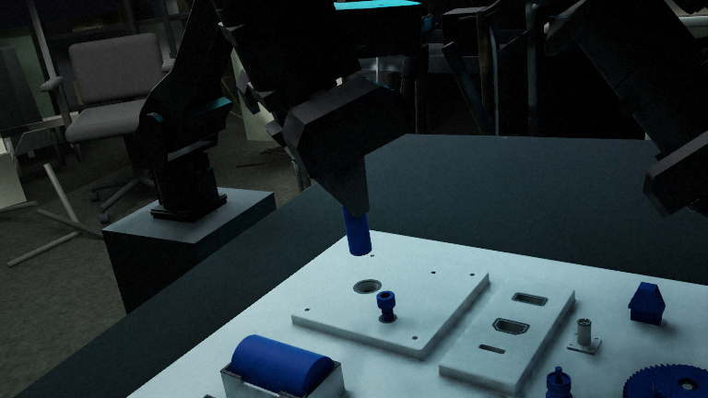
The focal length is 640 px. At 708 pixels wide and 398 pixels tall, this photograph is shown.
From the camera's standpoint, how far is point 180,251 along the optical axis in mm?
668

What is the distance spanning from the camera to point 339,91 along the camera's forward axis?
34.0cm

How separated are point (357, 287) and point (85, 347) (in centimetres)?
21.3

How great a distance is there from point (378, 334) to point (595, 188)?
33.1 cm

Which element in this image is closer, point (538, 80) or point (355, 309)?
point (355, 309)

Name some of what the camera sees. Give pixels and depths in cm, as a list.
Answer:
- cart (511, 48): 169.8 cm
- smooth blue cylinder (361, 239): 44.1 cm
- light stand (449, 50): 107.5 cm
- large blue cylinder (255, 365): 38.5 cm

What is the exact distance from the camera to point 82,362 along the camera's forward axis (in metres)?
0.472

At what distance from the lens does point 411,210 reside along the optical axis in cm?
65.5

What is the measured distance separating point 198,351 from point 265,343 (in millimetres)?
84

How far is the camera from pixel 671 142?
40.3 centimetres

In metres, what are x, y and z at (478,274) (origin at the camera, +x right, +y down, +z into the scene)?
(0.095, 0.057, 0.488)

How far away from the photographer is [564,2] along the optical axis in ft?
6.852

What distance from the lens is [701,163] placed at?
1.094ft

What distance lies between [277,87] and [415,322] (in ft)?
0.607

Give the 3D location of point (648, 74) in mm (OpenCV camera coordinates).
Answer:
(184, -78, 400)

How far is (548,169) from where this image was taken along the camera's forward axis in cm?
71.1

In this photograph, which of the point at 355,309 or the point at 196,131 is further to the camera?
the point at 196,131

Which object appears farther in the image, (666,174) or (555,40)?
(555,40)
